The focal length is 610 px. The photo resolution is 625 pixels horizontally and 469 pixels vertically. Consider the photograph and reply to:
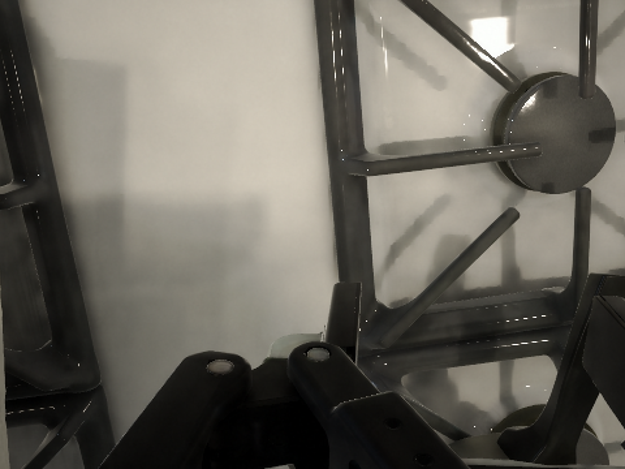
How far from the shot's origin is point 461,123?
0.360 metres

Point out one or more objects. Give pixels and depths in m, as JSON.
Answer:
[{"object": "burner grate", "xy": [340, 68], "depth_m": 0.307}]

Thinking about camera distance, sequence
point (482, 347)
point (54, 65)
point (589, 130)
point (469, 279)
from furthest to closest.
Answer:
point (469, 279), point (482, 347), point (589, 130), point (54, 65)

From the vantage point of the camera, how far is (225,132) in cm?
32.1

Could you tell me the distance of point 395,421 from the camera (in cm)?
9.3

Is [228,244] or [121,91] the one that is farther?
[228,244]

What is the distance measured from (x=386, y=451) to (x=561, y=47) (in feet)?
1.087

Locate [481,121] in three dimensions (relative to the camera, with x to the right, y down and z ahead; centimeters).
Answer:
(10.0, -6.7, 35.4)

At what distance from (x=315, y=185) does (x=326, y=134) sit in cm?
2.9

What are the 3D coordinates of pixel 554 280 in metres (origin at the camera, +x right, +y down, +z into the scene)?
(0.160, 0.031, 0.395)

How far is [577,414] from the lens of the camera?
295 mm

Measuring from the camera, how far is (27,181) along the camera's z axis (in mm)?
307

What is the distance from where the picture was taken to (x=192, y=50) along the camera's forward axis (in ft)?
1.012

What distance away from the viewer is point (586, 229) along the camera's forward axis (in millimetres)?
324

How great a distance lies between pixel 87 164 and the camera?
0.320 m

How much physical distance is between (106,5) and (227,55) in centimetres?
6.1

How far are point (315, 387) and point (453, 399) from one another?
331 mm

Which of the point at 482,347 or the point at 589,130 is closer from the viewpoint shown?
the point at 589,130
